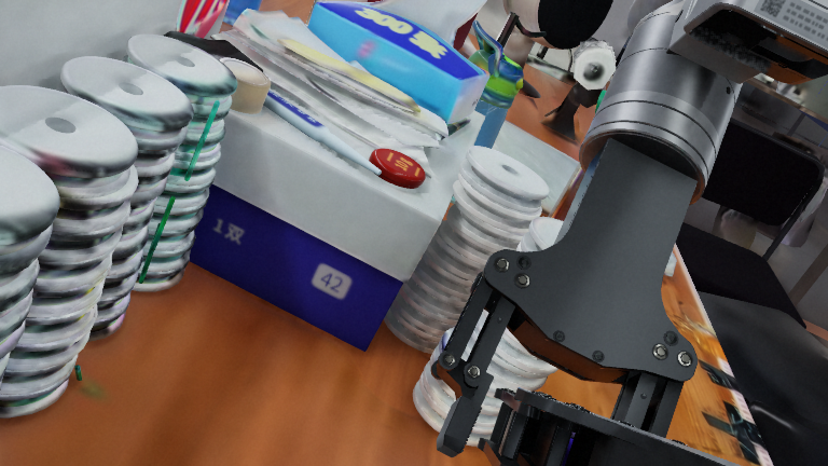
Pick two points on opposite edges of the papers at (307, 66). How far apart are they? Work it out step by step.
Real size ≈ 18.1 cm
Endpoints: (238, 17), (423, 148)
Size in the image = √((423 − 238)² + (148 − 17)²) = 227 px
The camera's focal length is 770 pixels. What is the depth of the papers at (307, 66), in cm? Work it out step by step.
Distance from the camera = focal length × real size ÷ size in the image = 770 × 18.1 ÷ 227 = 61.4 cm
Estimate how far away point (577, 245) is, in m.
0.311
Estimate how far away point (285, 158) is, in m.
0.522
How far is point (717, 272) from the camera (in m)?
2.088
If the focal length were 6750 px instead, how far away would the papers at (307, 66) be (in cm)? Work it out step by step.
Distance from the camera = focal length × real size ÷ size in the image = 6750 × 18.1 ÷ 227 = 538.2 cm
